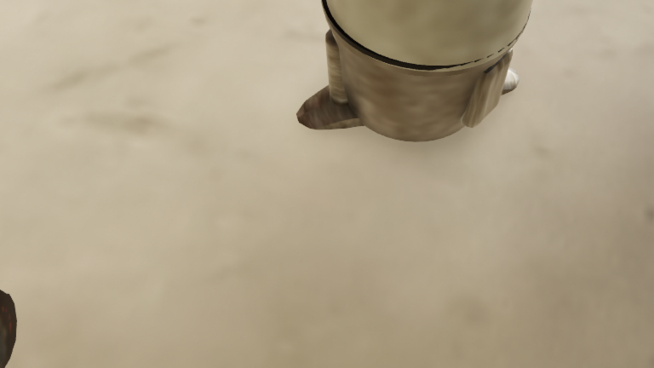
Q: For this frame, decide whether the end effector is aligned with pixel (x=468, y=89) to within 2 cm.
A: No.
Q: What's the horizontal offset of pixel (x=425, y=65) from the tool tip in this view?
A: The sideways correction needed to align the end effector with pixel (x=425, y=65) is 2 cm right.
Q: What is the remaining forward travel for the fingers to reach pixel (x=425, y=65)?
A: Counting only the direction the gripper points, pixel (x=425, y=65) is ahead of the jaw tips by 11 cm.
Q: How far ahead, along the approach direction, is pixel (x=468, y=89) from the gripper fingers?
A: Projected onto the approach axis, the distance from the fingertips to pixel (x=468, y=89) comes to 13 cm.
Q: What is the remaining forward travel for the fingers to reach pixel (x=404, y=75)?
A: Projected onto the approach axis, the distance from the fingertips to pixel (x=404, y=75) comes to 12 cm.
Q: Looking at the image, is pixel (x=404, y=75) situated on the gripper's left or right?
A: In this image, pixel (x=404, y=75) sits on the gripper's right.
